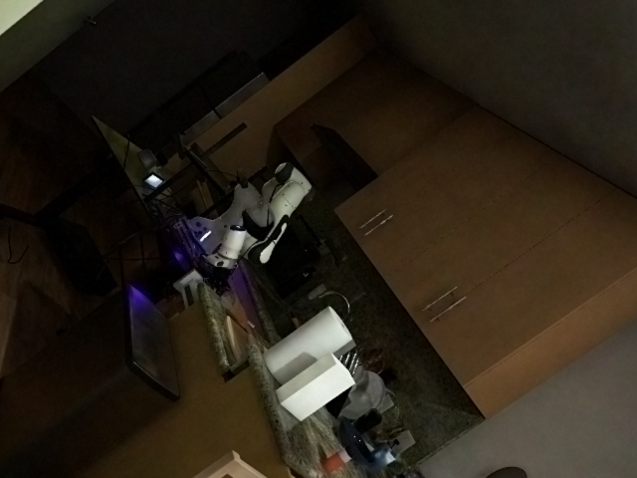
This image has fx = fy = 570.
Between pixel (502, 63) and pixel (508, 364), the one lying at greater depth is pixel (502, 63).
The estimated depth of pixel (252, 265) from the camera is 3.4 m.
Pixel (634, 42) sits 1.9 m from the camera.
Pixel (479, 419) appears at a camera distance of 2.6 m.
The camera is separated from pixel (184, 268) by 2.6 m.
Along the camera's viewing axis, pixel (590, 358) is 2.5 m out.
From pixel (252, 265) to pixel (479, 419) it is 1.5 m.
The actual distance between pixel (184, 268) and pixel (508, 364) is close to 1.5 m.
